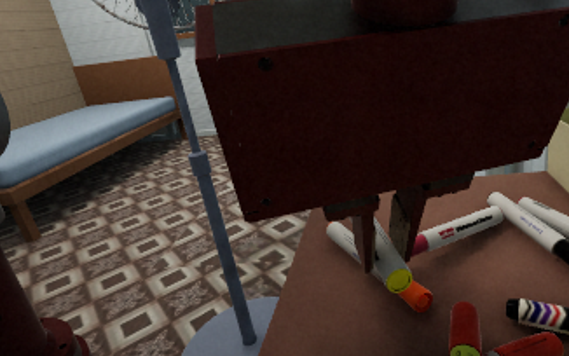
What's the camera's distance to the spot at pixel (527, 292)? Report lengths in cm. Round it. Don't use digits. twenty-four centimetres
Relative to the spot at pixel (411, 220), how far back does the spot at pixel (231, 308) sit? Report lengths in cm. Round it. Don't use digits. one hundred twenty-eight centimetres
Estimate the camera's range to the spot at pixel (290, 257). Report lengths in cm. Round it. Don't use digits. one hundred seventy-five centimetres
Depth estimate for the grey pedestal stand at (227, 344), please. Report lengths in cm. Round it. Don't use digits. one hundred thirty centimetres
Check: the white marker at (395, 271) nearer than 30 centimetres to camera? yes
